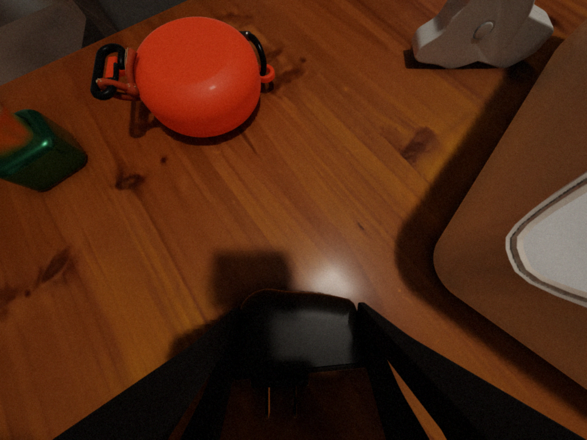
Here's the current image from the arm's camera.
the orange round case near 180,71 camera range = 11.9 centimetres
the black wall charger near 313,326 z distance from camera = 9.6 centimetres
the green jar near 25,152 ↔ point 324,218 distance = 18.1 centimetres
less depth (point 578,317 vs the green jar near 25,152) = Point 578,317
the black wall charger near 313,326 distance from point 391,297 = 5.4 centimetres
